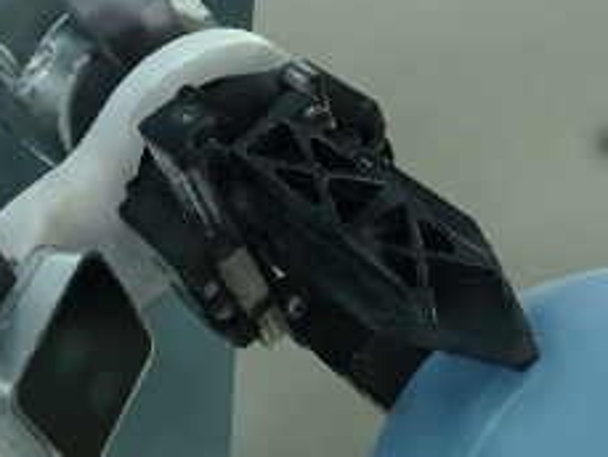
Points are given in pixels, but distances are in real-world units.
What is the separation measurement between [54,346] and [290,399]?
132mm

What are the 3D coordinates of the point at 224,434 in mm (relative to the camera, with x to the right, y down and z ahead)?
(-103, 269, 1390)

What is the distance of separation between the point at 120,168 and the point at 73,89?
0.036 meters

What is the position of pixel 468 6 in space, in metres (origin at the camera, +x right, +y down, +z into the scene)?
(0.076, -0.103, 0.486)

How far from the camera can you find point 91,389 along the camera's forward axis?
245 millimetres

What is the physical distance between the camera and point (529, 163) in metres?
0.393

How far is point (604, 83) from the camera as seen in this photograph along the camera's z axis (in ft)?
1.355

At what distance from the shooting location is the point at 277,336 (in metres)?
0.273

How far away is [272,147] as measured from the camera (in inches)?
9.01

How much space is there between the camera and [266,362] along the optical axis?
0.365m

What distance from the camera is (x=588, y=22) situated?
0.446 metres

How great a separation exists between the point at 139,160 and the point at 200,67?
0.026m

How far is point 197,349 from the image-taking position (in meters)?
1.524

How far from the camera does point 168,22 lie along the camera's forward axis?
10.31 inches

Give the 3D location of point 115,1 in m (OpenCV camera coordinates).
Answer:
(-0.045, -0.055, 0.260)
